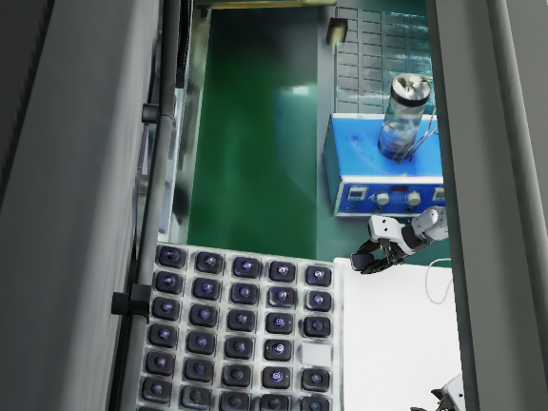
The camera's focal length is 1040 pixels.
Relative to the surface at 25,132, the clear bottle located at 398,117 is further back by 1.4 m.
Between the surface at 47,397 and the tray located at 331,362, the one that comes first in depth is the surface at 47,397.
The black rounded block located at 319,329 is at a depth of 1.9 m.
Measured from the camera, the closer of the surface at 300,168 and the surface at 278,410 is the surface at 278,410.
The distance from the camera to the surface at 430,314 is 2.1 m.
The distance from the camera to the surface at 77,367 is 1.3 m.
